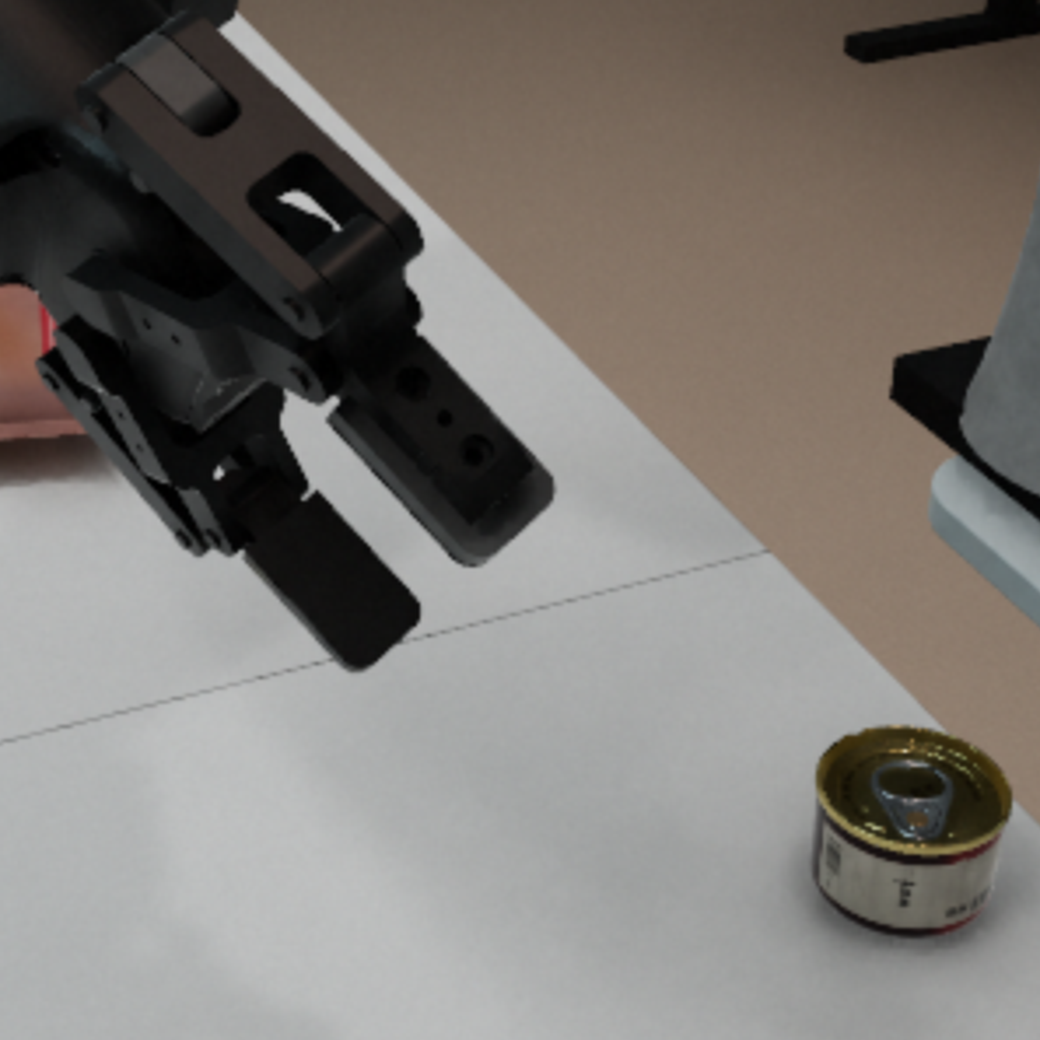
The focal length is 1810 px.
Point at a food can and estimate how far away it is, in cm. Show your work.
Location: (898, 845)
Endpoints: (901, 938), (919, 728)
Apparent size = sqrt((919 - 901)^2 + (938 - 728)^2) = 211 px
True size: about 6.2 cm
Depth = focal length * true size / apparent size = 1810 * 6.2 / 211 = 53.2 cm
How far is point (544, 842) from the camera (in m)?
0.554
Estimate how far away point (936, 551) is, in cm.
200.9
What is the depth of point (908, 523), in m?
2.059
